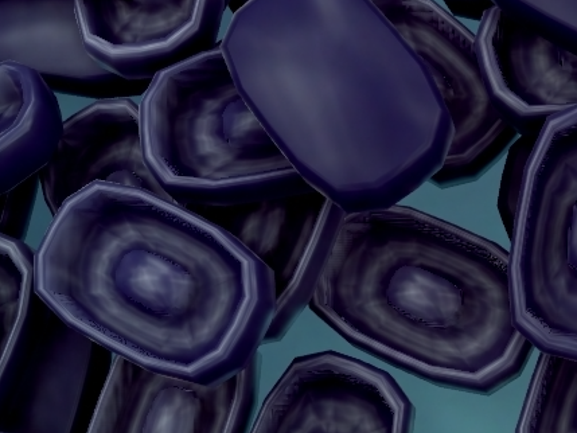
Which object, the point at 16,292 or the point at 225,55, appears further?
the point at 16,292

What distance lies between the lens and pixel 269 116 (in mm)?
254

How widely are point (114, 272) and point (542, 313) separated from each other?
88 millimetres

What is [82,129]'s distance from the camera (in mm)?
311

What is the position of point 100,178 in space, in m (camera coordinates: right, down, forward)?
(-0.044, -0.009, 0.313)

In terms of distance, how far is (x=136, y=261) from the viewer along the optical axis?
0.27m

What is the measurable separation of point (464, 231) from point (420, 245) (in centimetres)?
1.4

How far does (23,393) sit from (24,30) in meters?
0.09

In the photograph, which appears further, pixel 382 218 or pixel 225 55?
pixel 382 218

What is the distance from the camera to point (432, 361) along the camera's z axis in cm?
28.3

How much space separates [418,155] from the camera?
246mm

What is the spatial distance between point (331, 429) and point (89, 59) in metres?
0.10

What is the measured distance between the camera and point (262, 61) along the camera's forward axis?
0.845 feet

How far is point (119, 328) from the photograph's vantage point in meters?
0.27

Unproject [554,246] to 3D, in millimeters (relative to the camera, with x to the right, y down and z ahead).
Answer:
(53, 6, 264)

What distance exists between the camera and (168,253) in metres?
0.28

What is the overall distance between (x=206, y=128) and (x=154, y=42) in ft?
0.07

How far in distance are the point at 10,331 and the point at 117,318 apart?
1.01 inches

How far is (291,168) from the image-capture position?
0.26 metres

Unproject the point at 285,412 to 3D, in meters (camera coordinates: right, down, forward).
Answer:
(-0.001, 0.042, 0.287)
